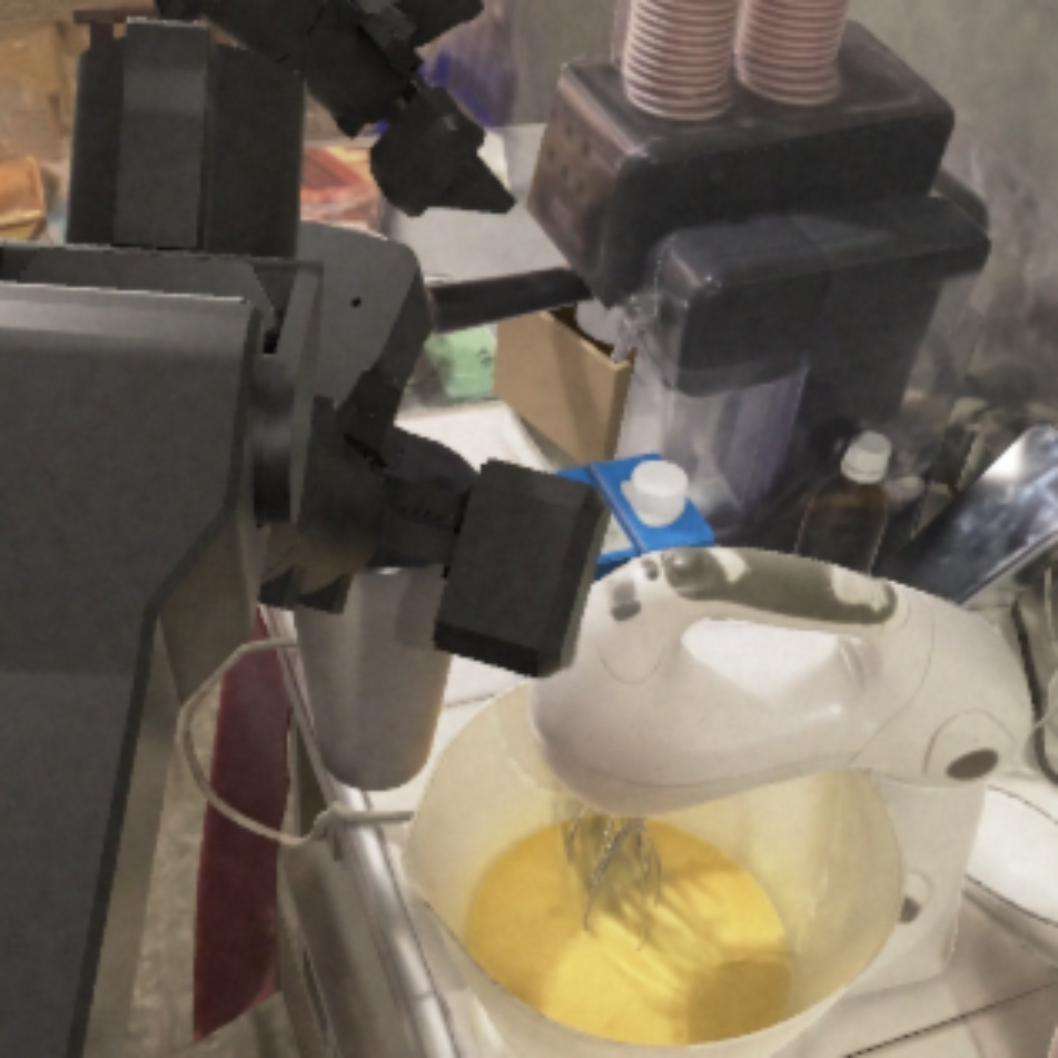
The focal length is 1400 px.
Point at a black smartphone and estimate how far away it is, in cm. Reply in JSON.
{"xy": [966, 562], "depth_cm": 91.2}
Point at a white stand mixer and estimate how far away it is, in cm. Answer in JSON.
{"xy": [909, 705], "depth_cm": 63.7}
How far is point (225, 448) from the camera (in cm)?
25.2
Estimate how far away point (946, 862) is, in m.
0.735
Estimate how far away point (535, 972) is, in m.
0.707
